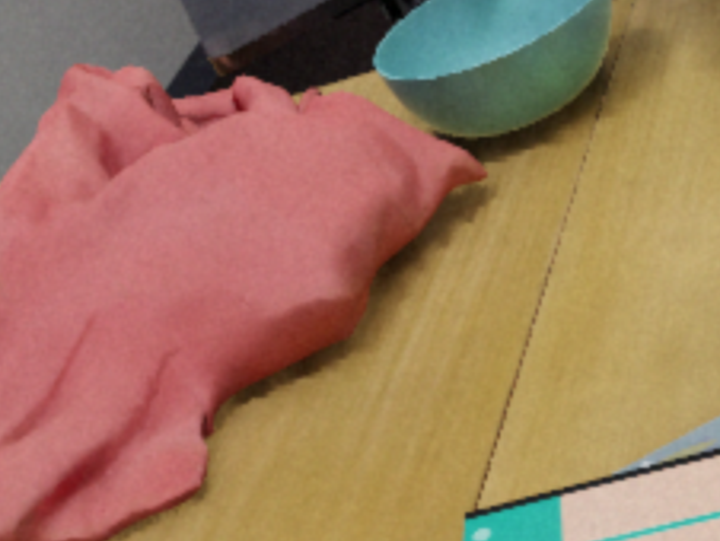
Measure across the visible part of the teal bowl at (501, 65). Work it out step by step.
Real size ≈ 16.8 cm
Opposite edges: (376, 54), (605, 54)
Size in the image = 605 - 376 = 229 px
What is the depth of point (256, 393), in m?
0.772
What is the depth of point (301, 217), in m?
0.762
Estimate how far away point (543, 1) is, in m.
0.951
